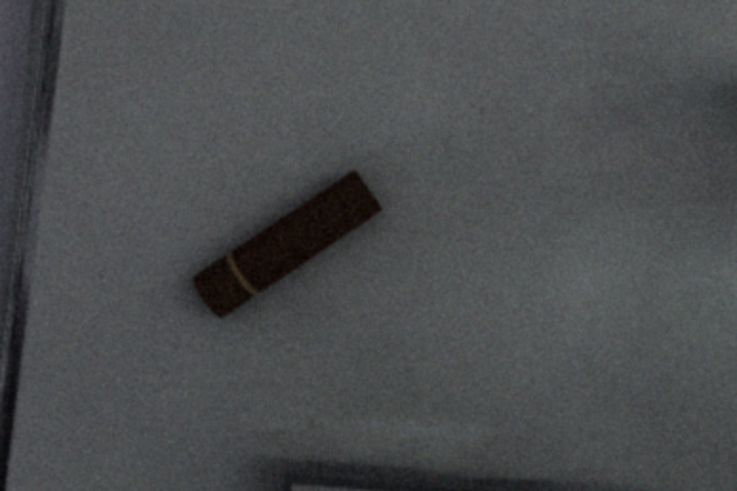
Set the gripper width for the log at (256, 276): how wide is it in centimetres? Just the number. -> 4.4
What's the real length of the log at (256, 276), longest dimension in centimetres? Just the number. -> 13.4
